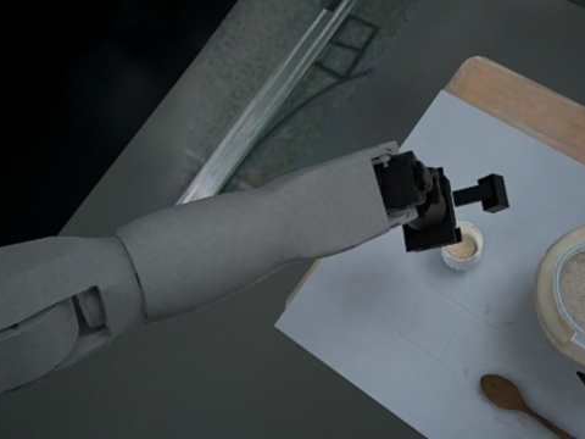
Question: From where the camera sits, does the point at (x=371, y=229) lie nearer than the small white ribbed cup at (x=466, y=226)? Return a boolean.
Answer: True

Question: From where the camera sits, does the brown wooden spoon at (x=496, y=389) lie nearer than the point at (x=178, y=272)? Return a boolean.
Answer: False

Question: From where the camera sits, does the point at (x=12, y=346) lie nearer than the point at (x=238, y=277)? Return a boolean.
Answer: True

